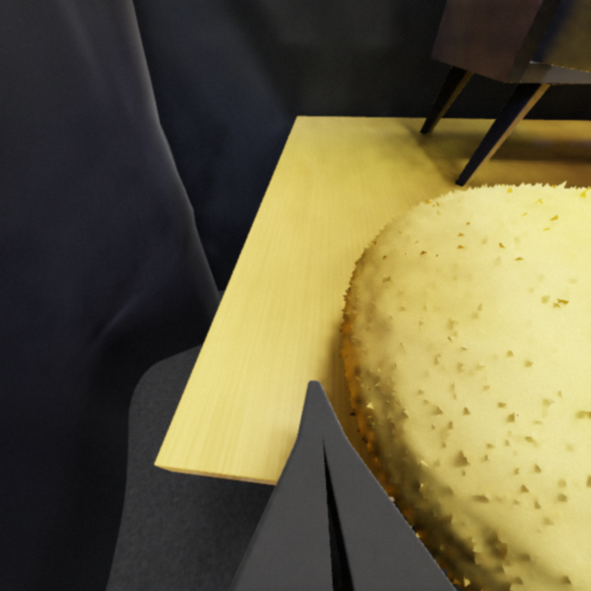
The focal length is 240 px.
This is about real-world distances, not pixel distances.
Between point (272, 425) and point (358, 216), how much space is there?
26.0 centimetres

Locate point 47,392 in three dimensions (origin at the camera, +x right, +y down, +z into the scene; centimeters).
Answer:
(-50.8, 20.0, 49.9)

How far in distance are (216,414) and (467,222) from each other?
166 mm

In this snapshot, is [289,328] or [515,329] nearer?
[515,329]

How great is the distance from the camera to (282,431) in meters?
0.146

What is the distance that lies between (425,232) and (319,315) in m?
0.115

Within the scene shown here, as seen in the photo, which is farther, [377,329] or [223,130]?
[223,130]

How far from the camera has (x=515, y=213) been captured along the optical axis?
0.087 metres

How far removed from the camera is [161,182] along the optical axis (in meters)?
0.511

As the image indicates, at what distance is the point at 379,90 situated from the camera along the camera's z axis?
0.625 m

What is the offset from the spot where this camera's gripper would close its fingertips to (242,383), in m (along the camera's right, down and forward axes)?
(-0.044, 0.018, 0.055)

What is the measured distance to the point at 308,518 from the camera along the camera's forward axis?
2.07 inches

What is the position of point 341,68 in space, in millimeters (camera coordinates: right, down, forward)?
(112, -555, 597)

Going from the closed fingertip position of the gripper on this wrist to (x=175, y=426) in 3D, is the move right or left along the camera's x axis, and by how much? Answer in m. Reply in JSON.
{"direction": "left", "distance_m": 0.081}

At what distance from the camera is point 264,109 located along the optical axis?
2.119 ft

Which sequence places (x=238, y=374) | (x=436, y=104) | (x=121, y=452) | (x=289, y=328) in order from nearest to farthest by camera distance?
(x=238, y=374) < (x=289, y=328) < (x=436, y=104) < (x=121, y=452)

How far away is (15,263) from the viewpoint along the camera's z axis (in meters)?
0.421

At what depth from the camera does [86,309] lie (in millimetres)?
585

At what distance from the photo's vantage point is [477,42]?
1.059ft

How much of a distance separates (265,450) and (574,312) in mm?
145

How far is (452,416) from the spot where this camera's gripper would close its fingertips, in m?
0.058

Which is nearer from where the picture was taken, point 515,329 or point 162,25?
point 515,329

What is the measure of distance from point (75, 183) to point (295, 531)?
1.888 ft

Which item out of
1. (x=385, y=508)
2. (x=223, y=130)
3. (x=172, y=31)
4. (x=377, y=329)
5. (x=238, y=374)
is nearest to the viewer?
(x=385, y=508)

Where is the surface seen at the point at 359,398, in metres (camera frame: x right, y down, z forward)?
(0.025, 0.041, 0.096)

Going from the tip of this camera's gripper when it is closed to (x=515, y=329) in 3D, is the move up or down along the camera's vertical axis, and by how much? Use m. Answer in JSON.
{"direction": "up", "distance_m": 0.034}

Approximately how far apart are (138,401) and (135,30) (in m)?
1.003
